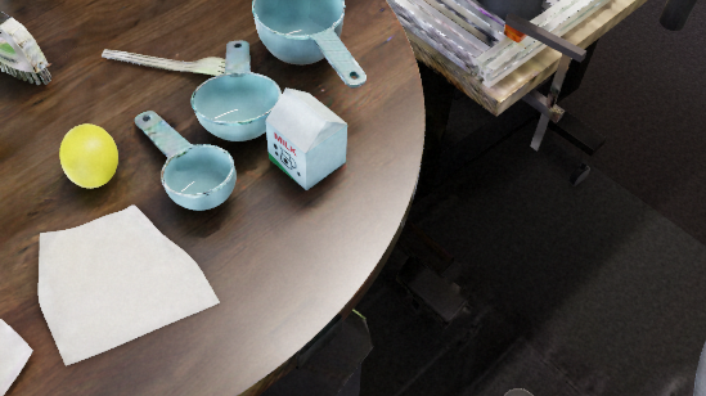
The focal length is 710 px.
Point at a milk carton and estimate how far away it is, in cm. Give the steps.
Location: (316, 149)
Endpoints: (270, 111), (339, 166)
Apparent size = sqrt((339 - 270)^2 + (166 - 111)^2) = 88 px
Real size ≈ 8.3 cm
Depth = focal length * real size / apparent size = 710 * 8.3 / 88 = 67.0 cm
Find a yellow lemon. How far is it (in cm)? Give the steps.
Location: (79, 147)
Endpoints: (89, 125), (89, 187)
Apparent size = 187 - 125 = 62 px
Real size ≈ 5.6 cm
Depth = focal length * real size / apparent size = 710 * 5.6 / 62 = 64.1 cm
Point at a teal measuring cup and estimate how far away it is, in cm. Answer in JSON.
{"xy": [216, 106], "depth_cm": 67.9}
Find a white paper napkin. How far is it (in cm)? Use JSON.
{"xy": [98, 275], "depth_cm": 57.5}
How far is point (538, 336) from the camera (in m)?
1.789
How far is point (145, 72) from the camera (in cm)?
70.8
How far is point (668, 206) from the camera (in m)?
2.076
